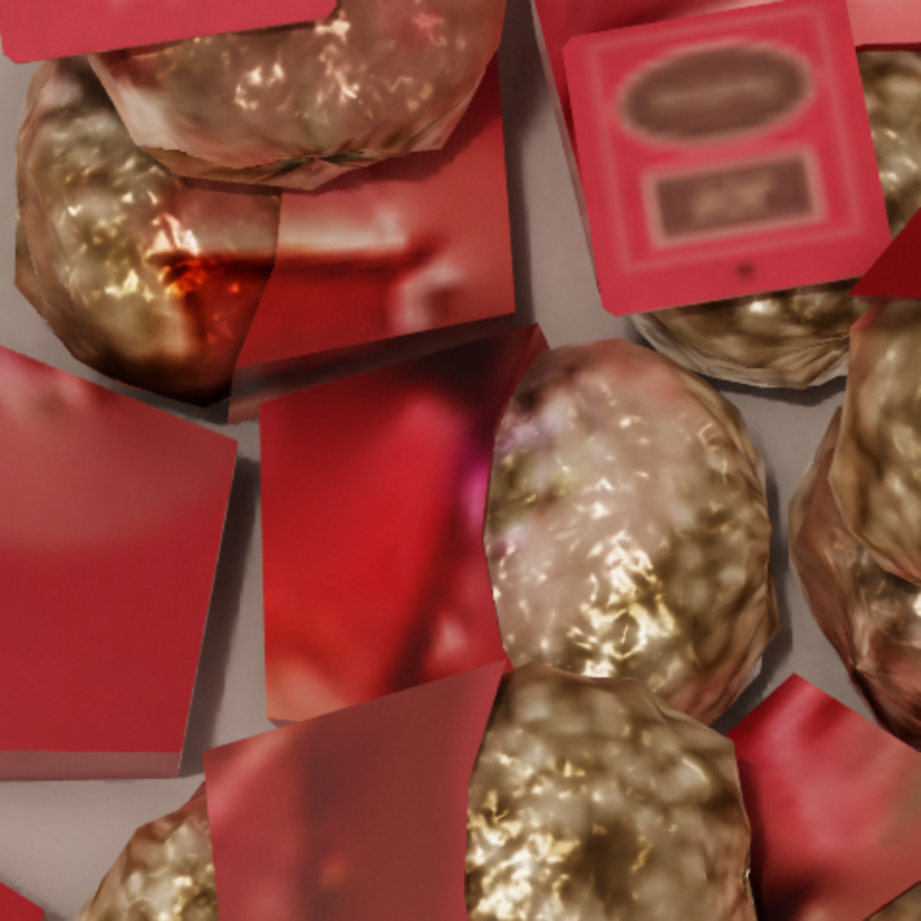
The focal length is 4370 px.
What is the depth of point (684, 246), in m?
0.748
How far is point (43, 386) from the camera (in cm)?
76.2
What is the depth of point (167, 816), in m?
0.741
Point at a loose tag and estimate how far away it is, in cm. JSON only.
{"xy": [760, 175], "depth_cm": 75.1}
